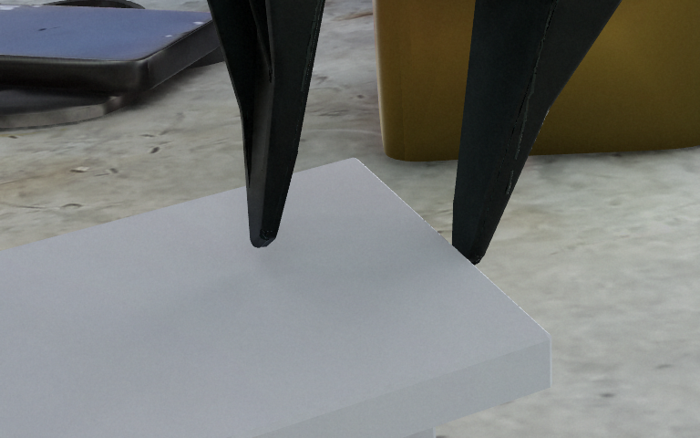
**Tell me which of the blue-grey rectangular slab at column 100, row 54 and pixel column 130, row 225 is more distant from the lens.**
the blue-grey rectangular slab at column 100, row 54

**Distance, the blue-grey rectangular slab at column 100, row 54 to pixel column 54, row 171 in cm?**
8.1 cm

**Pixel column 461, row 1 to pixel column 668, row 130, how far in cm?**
8.4 cm

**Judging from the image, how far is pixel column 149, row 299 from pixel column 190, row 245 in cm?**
2.4 cm

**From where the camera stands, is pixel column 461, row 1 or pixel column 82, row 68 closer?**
pixel column 461, row 1

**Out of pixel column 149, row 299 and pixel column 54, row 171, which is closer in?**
pixel column 149, row 299

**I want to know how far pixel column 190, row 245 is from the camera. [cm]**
41.9 cm

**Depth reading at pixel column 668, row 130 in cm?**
68.1 cm

